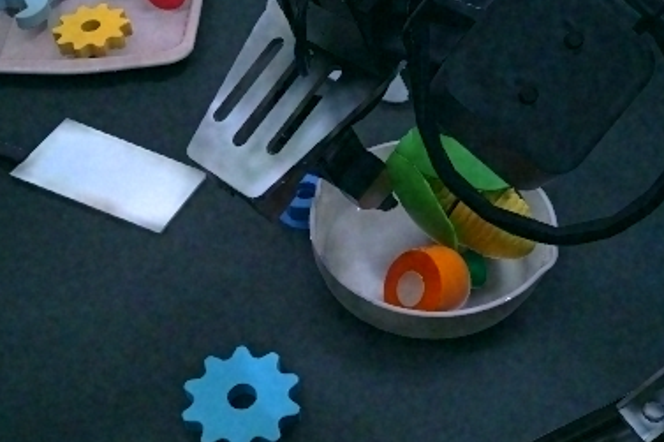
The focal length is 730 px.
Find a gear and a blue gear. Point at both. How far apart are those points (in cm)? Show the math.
Gear: pixel (74, 39), depth ~ 49.2 cm
Blue gear: pixel (284, 411), depth ~ 32.0 cm
Offset across the image ~ 26.8 cm
Depth offset = 49.2 - 32.0 = 17.2 cm
Straight-line distance = sqrt(offset across the image**2 + depth offset**2) = sqrt(26.8**2 + 17.2**2) = 31.8 cm
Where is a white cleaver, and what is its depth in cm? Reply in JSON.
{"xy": [141, 184], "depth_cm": 41.9}
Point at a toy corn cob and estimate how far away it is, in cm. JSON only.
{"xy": [425, 215], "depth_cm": 34.1}
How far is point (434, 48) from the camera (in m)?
0.22
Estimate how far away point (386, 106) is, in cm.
45.0
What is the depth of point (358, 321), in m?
0.36
